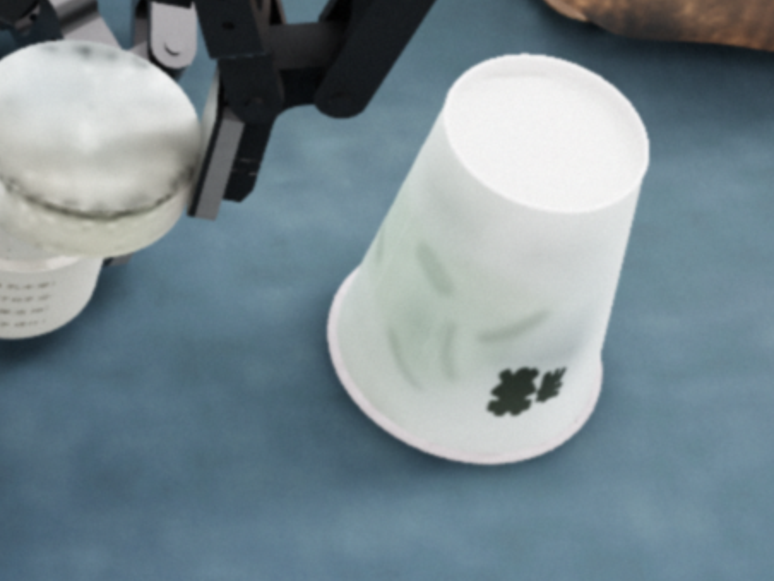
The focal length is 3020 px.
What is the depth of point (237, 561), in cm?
74.0
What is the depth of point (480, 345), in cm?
74.6
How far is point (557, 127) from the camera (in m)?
0.74
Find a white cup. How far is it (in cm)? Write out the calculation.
Pixel: (516, 317)
Edges: (442, 457), (527, 54)
Size in pixels = sqrt((527 - 442)^2 + (457 - 54)^2) = 412 px
Actual size ≈ 10.5 cm
Depth = focal length * actual size / size in pixels = 3020 * 10.5 / 412 = 77.0 cm
